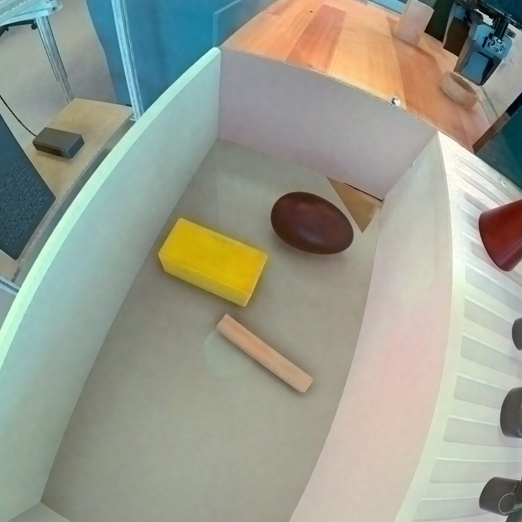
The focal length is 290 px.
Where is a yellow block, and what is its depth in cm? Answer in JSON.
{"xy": [200, 263], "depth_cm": 16.5}
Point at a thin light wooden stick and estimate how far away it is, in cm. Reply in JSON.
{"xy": [232, 329], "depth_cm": 17.0}
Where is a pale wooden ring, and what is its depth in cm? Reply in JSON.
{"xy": [463, 98], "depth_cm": 16.2}
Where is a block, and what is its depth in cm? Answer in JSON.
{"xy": [404, 28], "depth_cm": 20.4}
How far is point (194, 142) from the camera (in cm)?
19.6
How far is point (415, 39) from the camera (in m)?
0.211
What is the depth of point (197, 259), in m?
0.166
